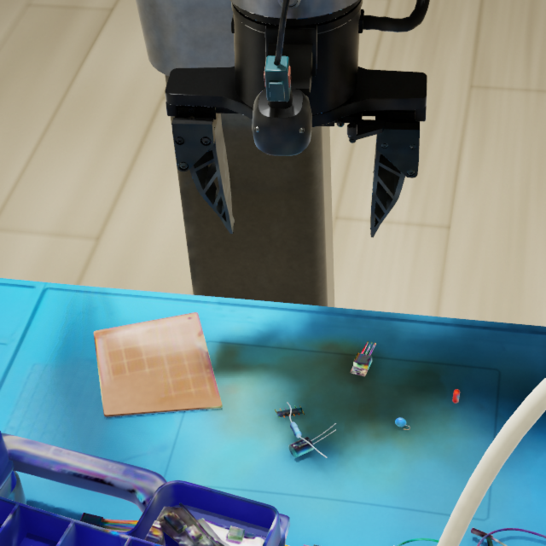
distance from camera to the brown circuit board at (172,362) (mm):
822
sensor-to-small electronic component at (364,362) distance (mm):
808
the surface at (218,185) distance from viewpoint (mm):
745
foreground pick, the surface at (157,341) vs the surface at (287,68):
surface at (287,68)
depth reading for the surface at (403,357) (mm):
819
